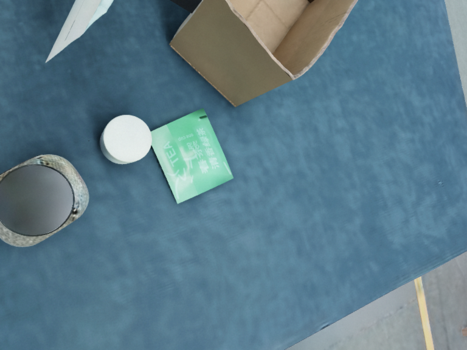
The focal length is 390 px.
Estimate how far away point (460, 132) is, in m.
0.76
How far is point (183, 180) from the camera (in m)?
0.50
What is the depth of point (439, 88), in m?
0.74
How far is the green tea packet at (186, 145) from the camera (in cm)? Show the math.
Physical span ≈ 10.1 cm
Edges: (175, 120), (206, 190)
Span in pixels = sqrt((206 - 175)^2 + (190 - 120)^2) = 77 px
Depth = focal length * physical span / span in pixels = 390 * 10.1 / 77 = 51.2 cm
